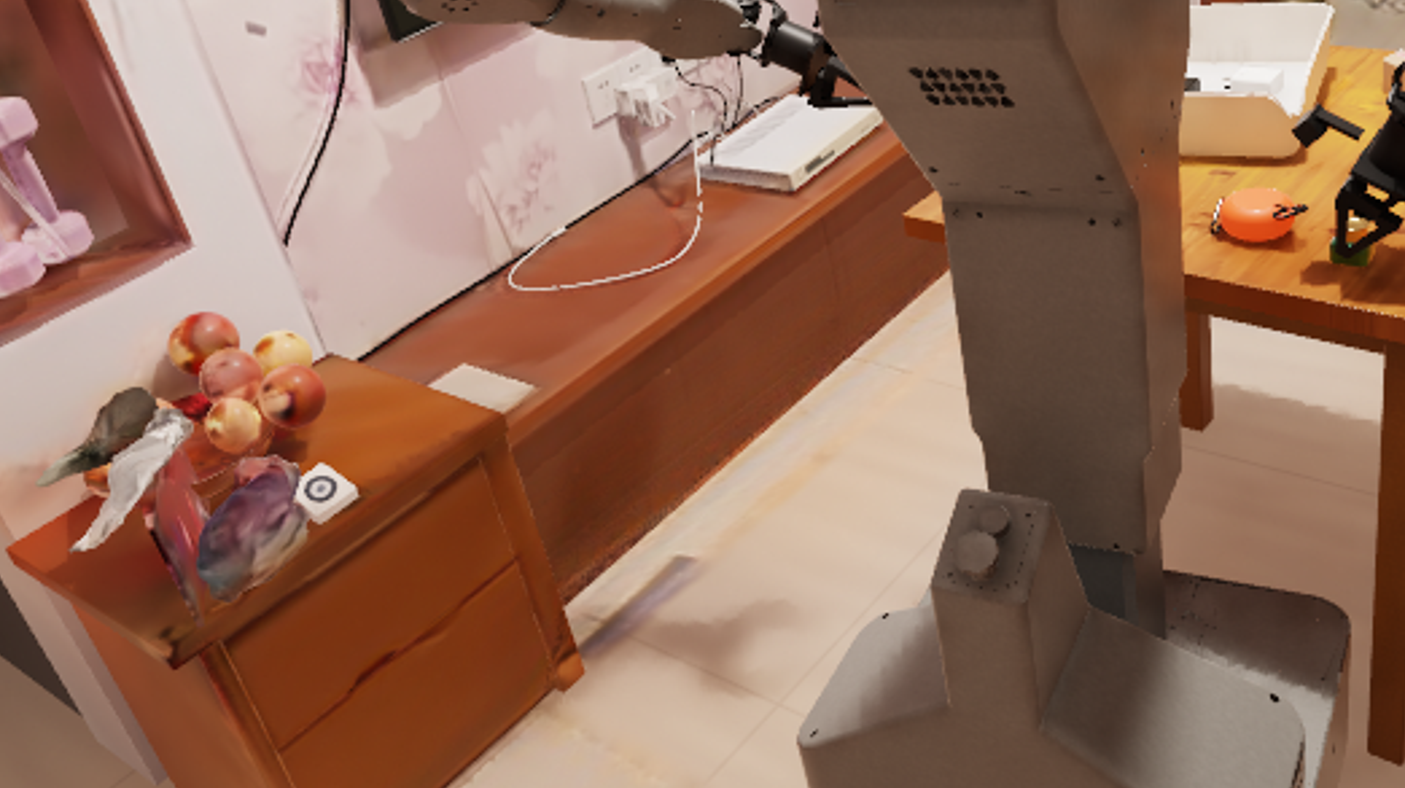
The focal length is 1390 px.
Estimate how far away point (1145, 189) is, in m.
1.21
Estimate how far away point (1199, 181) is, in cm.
168.8
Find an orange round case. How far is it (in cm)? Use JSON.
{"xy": [1266, 216], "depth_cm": 151.4}
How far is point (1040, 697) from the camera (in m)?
1.24
